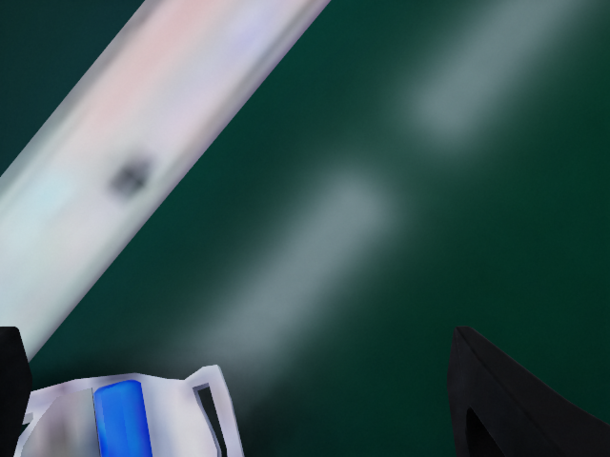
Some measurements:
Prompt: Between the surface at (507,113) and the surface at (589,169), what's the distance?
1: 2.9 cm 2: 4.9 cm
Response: 1

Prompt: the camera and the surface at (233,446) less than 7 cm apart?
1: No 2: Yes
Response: 1

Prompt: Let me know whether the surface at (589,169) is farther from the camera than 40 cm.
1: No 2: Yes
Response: 1

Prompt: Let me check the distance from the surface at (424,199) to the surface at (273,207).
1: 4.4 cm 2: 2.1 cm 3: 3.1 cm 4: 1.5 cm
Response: 1

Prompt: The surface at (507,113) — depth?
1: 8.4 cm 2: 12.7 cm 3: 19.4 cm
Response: 3

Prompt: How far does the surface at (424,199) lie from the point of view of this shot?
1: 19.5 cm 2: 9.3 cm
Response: 1

